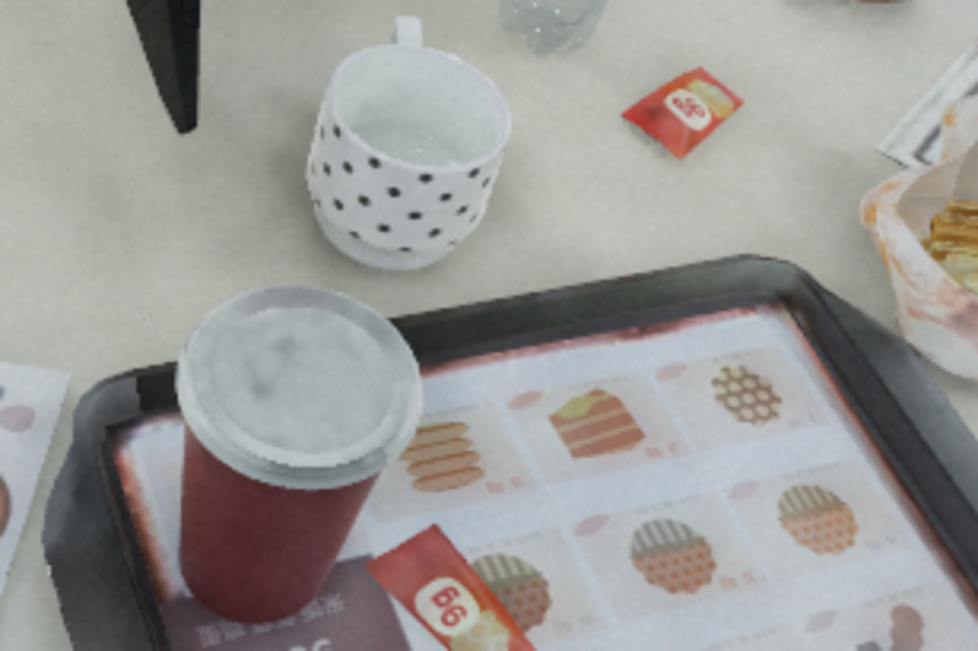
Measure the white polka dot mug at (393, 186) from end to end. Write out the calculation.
True span ≈ 11.2 cm
Opposite edges: (368, 262), (438, 51)
Span in the image = √((438 − 368)² + (262 − 51)²) = 222 px
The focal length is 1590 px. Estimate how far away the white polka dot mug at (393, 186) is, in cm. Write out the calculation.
Distance = focal length × true span / span in the image = 1590 × 11.2 / 222 = 80.2 cm
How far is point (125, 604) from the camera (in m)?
0.609
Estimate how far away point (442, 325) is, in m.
0.756
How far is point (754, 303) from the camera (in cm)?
84.0
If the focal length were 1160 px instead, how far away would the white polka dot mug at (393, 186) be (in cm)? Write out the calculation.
Distance = focal length × true span / span in the image = 1160 × 11.2 / 222 = 58.5 cm
